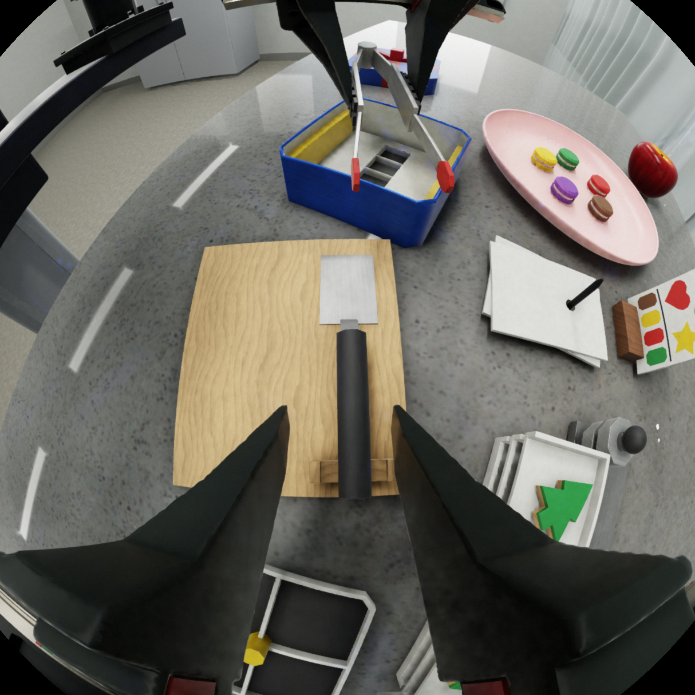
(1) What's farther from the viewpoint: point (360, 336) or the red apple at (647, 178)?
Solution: Probably the red apple at (647, 178).
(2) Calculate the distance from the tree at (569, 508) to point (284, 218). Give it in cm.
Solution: Best guess: 25.9 centimeters.
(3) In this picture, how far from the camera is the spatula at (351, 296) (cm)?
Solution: I'd say 18.4 centimeters.
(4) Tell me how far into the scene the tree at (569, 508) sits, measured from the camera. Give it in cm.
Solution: 10.8 centimeters from the camera.
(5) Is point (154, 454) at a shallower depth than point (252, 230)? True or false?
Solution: True.
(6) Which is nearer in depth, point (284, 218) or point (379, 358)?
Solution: point (379, 358)
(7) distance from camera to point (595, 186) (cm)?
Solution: Close to 23.2 centimeters.
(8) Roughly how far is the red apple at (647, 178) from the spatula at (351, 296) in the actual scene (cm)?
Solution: My estimate is 48.0 centimeters.
